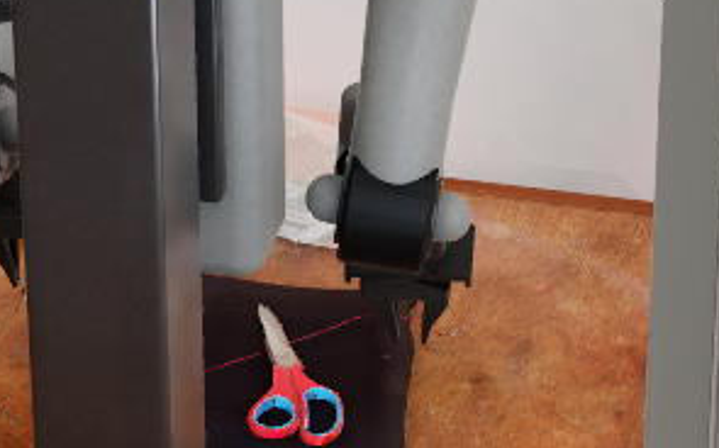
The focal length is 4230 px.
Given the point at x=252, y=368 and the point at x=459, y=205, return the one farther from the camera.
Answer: point at x=252, y=368
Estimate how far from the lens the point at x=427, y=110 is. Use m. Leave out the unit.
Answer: 2.97
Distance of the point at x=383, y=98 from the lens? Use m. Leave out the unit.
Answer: 2.97
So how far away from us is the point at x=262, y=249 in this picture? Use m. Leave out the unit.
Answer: 3.05
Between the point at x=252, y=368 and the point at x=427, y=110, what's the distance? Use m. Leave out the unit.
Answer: 0.56
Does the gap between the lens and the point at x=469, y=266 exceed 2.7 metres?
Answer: yep
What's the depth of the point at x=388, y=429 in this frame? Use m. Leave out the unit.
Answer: 3.40
